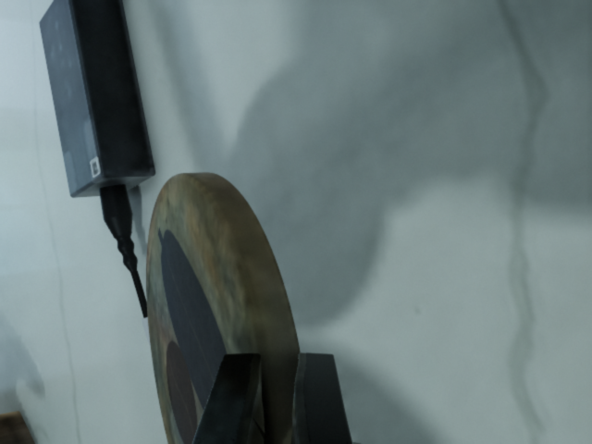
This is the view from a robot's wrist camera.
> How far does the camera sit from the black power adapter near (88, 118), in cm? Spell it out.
twenty-seven centimetres
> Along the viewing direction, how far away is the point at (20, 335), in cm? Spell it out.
fifty centimetres
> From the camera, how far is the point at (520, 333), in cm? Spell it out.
fifteen centimetres
